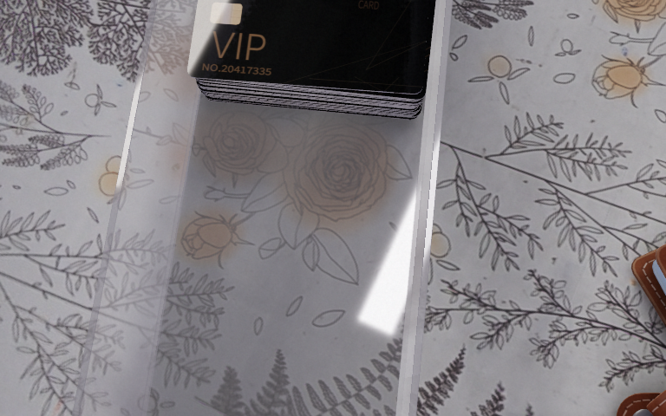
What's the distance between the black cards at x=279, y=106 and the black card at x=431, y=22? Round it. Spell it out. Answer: seven centimetres
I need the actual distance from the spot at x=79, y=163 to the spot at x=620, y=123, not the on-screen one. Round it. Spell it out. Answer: twenty-one centimetres
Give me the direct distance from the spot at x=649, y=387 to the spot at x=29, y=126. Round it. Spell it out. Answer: twenty-six centimetres
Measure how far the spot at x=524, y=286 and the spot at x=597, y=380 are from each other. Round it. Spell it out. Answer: four centimetres
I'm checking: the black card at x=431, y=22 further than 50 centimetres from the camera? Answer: no
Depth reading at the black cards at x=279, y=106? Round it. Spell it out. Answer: thirty centimetres
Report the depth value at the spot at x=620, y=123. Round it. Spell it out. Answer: twenty-nine centimetres
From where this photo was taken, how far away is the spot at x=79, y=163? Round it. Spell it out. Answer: thirty centimetres
